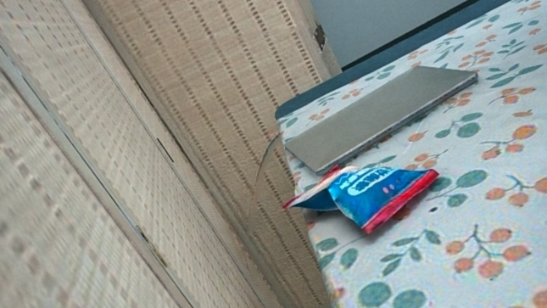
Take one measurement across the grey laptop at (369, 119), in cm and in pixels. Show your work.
Physical span: about 30.7 cm
Opposite edges: (300, 161), (453, 69)
Apparent span = sqrt((453 - 300)^2 + (161 - 69)^2) = 179 px
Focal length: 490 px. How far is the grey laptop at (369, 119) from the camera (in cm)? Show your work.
Distance from the camera = focal length * physical span / apparent span = 490 * 30.7 / 179 = 84.0 cm
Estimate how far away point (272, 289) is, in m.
1.578
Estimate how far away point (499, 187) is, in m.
0.525
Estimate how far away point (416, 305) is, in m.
0.432
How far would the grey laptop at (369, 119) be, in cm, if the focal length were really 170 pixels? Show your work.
Distance from the camera = focal length * physical span / apparent span = 170 * 30.7 / 179 = 29.2 cm
